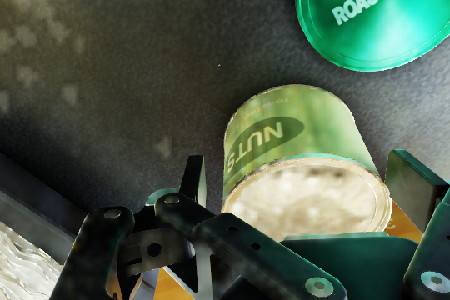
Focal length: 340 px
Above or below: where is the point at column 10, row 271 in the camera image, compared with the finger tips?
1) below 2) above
1) below

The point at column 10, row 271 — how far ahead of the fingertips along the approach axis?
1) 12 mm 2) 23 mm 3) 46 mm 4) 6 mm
2) 23 mm

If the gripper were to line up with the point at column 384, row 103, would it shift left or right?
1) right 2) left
1) right

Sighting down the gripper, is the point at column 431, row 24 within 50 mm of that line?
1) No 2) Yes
1) No

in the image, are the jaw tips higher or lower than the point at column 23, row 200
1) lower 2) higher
2) higher

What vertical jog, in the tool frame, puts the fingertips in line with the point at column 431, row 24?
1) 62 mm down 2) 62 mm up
2) 62 mm up

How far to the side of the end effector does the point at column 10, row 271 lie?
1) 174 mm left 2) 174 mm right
1) 174 mm left

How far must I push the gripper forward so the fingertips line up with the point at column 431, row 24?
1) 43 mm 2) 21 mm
2) 21 mm

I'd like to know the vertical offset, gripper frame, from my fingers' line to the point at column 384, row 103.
16 mm up.

